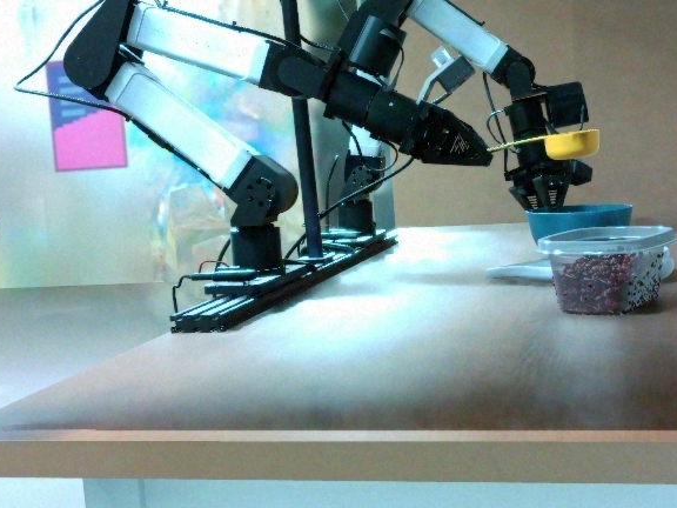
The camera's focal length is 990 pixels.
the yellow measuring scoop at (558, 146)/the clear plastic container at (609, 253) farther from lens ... The yellow measuring scoop
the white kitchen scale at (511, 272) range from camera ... 126.2 cm
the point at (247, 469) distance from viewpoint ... 64.1 cm
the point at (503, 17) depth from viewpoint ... 216.4 cm
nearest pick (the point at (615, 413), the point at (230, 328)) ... The point at (615, 413)
